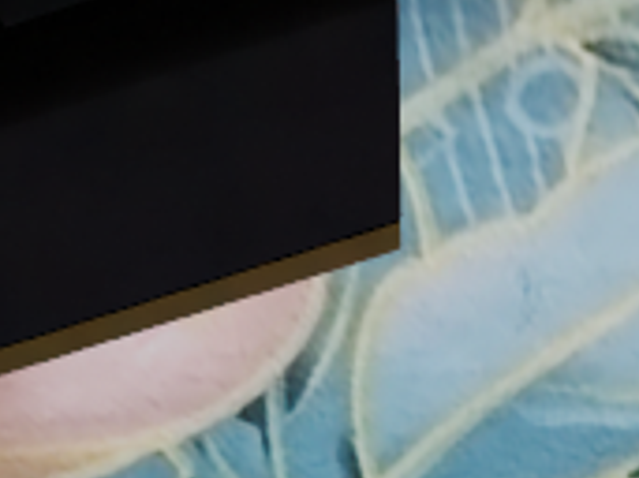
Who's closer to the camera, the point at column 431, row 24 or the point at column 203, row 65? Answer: point at column 203, row 65
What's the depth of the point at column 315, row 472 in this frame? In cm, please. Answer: 68.2
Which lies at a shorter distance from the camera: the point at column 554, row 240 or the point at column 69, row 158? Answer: point at column 69, row 158
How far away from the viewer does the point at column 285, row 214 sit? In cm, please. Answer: 34.8
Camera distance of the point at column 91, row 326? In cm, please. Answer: 35.8
